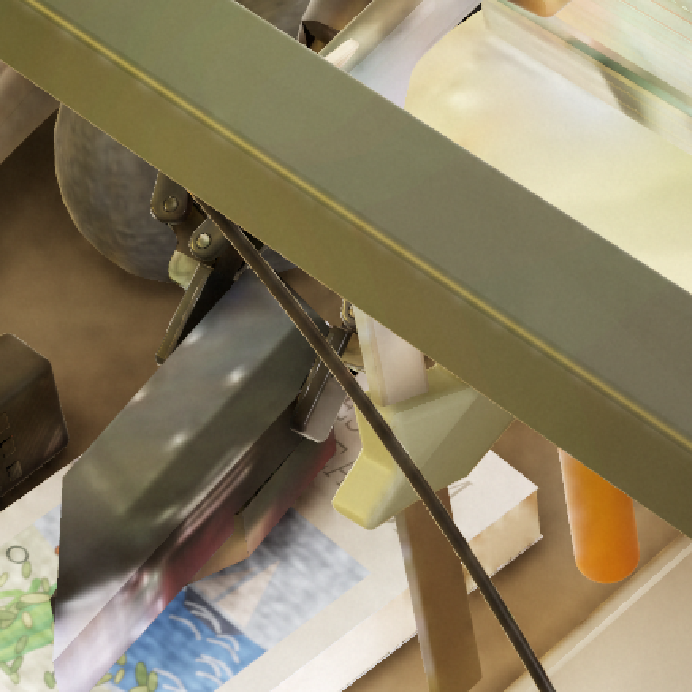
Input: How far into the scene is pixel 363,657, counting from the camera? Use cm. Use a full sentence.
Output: The distance between the lens and pixel 363,657 is 133.5 cm.
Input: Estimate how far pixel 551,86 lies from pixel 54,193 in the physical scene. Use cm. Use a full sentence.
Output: The real-world distance between pixel 54,193 and pixel 551,86 is approximately 45.5 cm.
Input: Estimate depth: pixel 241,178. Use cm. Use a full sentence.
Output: From where the picture was taken, pixel 241,178 is about 65.6 cm away.
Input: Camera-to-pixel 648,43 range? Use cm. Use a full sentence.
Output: The camera depth at pixel 648,43 is 104.9 cm.
